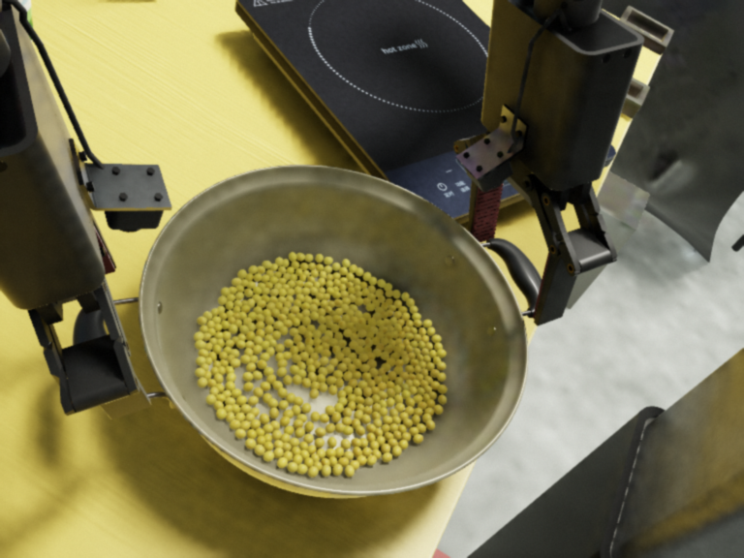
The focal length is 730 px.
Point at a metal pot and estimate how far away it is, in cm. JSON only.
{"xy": [399, 247], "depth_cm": 61.1}
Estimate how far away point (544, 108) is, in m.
0.434
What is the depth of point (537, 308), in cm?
53.1
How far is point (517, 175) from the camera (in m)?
0.501
